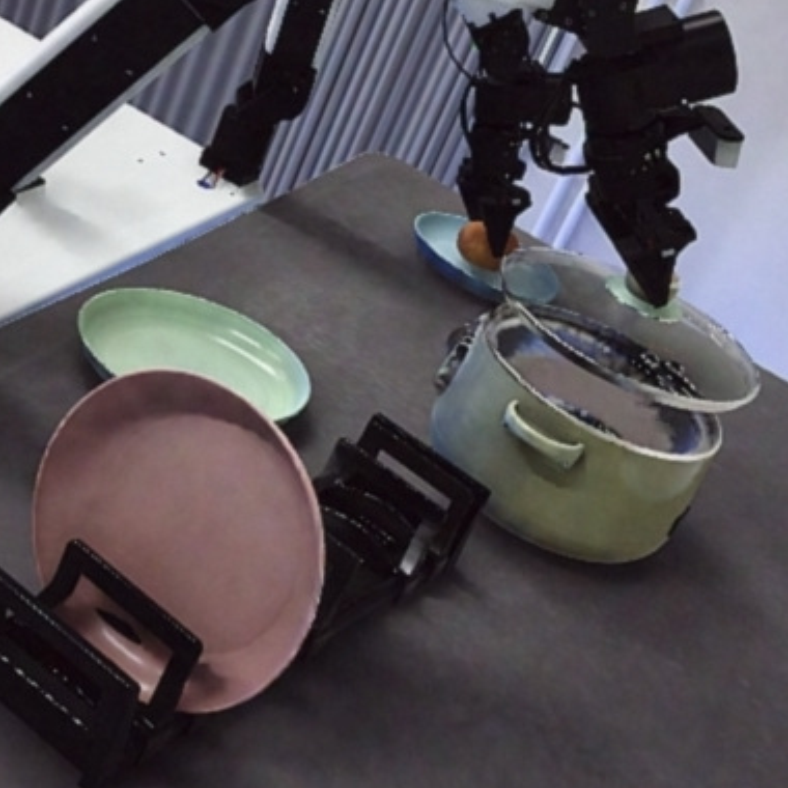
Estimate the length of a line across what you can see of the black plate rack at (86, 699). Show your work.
Physical size ≈ 9.4 cm
Edges: (23, 721), (140, 590)
Size in pixels = sqrt((140 - 23)^2 + (721 - 590)^2) = 176 px
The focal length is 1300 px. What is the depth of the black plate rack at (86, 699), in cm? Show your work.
Distance = focal length * physical size / size in pixels = 1300 * 9.4 / 176 = 69.4 cm
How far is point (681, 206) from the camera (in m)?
2.468
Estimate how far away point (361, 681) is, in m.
0.881
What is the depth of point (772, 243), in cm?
245.3
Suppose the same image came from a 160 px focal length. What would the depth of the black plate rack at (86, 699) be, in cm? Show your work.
Distance = focal length * physical size / size in pixels = 160 * 9.4 / 176 = 8.5 cm
